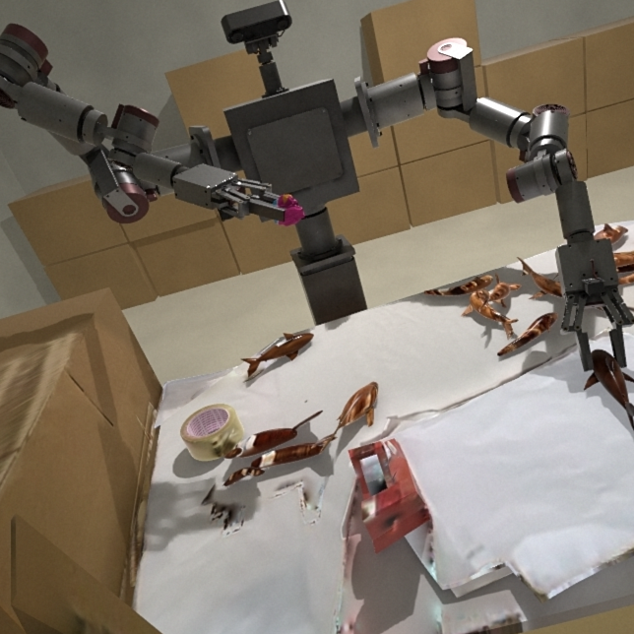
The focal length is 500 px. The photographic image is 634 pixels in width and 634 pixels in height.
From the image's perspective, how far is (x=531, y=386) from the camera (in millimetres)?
819

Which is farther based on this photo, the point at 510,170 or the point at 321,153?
the point at 321,153

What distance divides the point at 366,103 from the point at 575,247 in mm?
649

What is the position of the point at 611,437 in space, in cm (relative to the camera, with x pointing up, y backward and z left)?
(-17.0, -67.6, -41.5)

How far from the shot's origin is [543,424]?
73.4 cm

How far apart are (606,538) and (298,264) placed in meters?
1.001

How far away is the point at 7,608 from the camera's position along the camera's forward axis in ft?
1.664

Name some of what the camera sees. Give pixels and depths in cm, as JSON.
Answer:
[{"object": "cardboard carton", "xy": [79, 329], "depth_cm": 91.5}, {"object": "dark brown wooden shark", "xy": [608, 363], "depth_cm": 73.5}]

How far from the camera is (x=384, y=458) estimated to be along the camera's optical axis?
0.713 metres

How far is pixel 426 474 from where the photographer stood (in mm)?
722

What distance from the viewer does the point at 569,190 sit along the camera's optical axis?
828 mm

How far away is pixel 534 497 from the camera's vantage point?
62.5 centimetres

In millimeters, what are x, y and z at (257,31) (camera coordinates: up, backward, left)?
(647, -1135, 133)

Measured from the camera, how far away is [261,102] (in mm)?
1177

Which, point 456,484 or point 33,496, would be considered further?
point 456,484

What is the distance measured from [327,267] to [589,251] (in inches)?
28.27

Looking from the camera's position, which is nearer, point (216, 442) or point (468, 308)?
point (216, 442)

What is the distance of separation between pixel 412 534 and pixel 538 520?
0.158 metres
